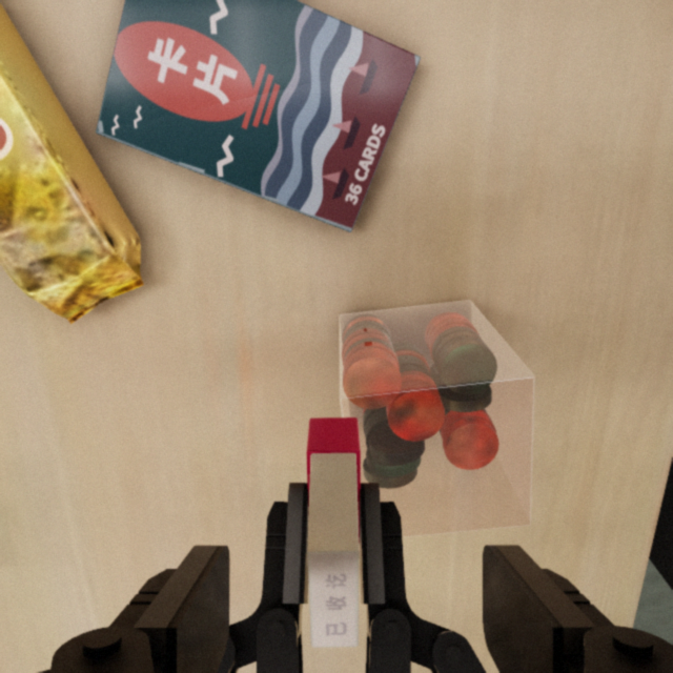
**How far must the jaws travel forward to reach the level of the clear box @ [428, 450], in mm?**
127 millimeters.

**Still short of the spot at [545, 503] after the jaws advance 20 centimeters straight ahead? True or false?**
True.

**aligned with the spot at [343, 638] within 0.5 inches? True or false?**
False.

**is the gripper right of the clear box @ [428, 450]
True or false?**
False.

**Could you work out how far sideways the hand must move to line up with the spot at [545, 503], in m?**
Right: 0.147 meters.

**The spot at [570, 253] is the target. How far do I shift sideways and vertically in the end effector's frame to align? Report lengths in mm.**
Right: 137 millimeters and up: 109 millimeters.

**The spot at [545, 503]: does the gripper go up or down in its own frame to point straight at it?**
Down.

